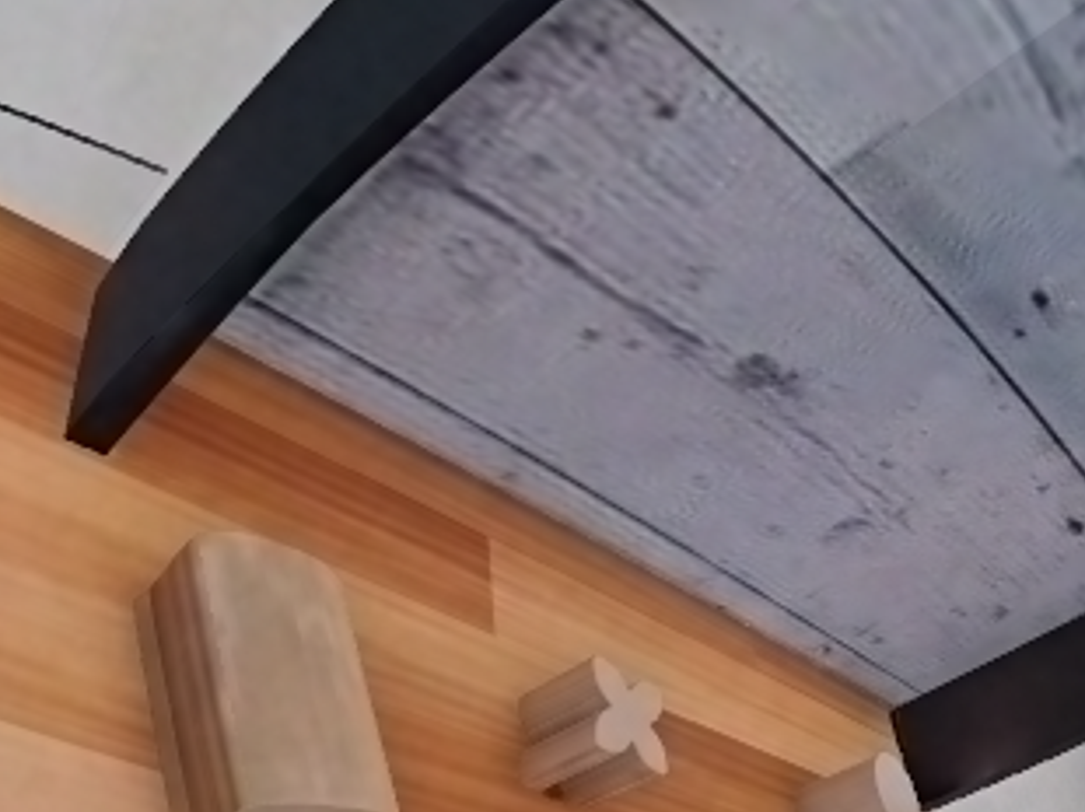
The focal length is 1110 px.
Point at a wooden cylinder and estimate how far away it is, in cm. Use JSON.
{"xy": [887, 796], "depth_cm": 30.9}
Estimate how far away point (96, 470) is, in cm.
20.7
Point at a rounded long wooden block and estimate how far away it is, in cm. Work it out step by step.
Pixel: (260, 663)
Edge pixels: (154, 730), (363, 678)
Apparent size = √((363 − 154)² + (730 − 678)²) = 215 px
True size ≈ 3.8 cm
Distance = focal length × true size / apparent size = 1110 × 3.8 / 215 = 19.6 cm
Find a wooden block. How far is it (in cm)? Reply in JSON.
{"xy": [596, 719], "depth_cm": 23.7}
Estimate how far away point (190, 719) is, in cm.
18.4
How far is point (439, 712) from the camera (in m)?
0.242
